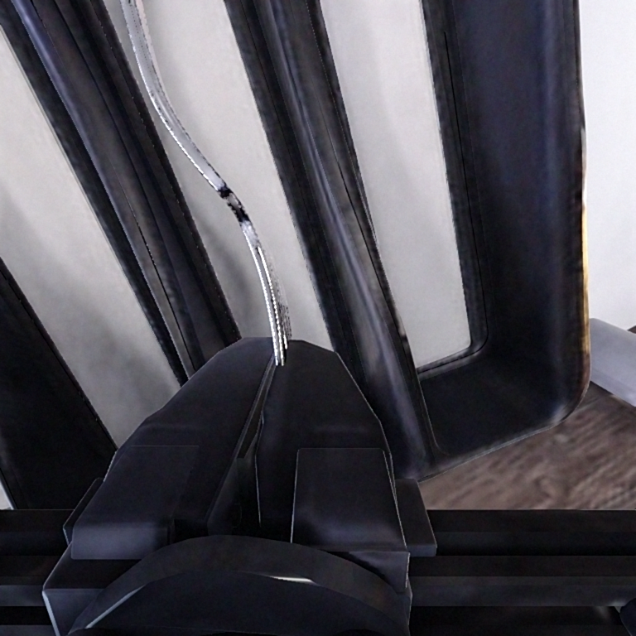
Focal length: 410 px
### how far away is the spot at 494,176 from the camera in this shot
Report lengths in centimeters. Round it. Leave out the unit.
14

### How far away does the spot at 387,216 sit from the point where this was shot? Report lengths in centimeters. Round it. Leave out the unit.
15

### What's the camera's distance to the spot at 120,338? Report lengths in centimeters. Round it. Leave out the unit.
14

